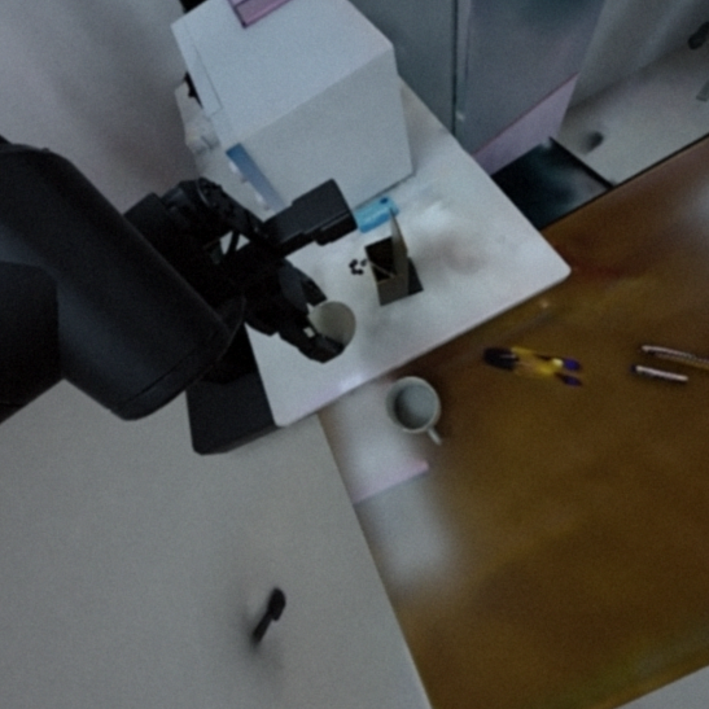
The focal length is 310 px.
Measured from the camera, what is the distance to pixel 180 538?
1.449 meters

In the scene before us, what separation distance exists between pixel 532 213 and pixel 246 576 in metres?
1.634

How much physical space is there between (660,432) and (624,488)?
0.101 m

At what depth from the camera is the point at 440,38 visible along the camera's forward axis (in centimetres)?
62.6

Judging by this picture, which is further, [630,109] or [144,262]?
[630,109]

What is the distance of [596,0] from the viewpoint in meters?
0.644

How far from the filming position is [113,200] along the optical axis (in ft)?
4.141

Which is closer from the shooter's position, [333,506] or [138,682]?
[333,506]

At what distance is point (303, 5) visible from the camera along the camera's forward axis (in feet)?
1.556

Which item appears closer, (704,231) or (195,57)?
(704,231)

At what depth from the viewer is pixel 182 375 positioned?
166mm

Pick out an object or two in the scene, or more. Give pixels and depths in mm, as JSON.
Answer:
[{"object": "dark open box", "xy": [406, 274], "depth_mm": 494}, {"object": "flat pink-purple box", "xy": [249, 9], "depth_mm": 505}, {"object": "large white box", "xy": [289, 110], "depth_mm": 427}, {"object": "off-white mug", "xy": [405, 395], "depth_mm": 568}]

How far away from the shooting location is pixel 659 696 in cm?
90.6

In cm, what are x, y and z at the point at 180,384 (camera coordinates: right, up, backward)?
(-8.6, -1.1, -16.6)

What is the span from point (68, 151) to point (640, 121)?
2.363 m

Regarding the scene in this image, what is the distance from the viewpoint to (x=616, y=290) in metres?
0.494

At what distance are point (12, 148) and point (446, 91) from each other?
956 mm

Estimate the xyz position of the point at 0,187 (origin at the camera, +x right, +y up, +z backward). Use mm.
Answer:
(-135, 68, -122)
